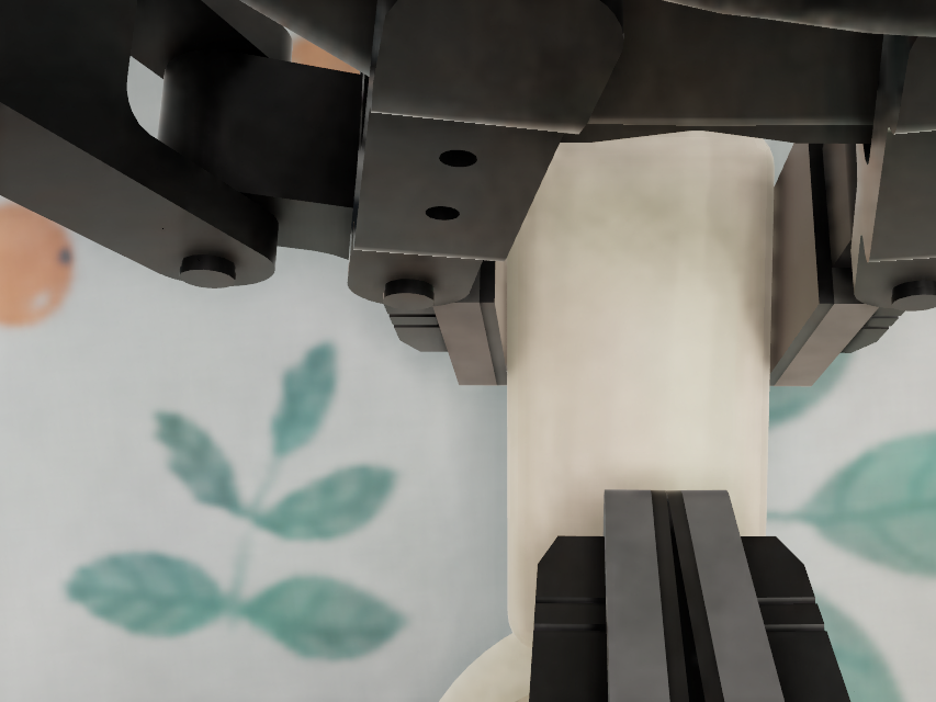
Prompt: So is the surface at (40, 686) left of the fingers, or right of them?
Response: Left!

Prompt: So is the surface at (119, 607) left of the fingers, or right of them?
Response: Left!

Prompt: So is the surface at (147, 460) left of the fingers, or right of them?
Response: Left!

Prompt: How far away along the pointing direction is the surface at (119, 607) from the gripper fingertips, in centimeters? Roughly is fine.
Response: About 6 cm along the axis.

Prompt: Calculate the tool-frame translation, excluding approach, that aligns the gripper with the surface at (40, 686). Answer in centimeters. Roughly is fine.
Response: Go 10 cm to the left and 6 cm down.

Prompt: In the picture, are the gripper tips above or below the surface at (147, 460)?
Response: The gripper tips appear below the surface at (147, 460) in the picture.

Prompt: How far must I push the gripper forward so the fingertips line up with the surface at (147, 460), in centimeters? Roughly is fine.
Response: Looks like 7 cm.

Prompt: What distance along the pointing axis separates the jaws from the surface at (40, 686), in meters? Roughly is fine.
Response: 0.05 m ahead.

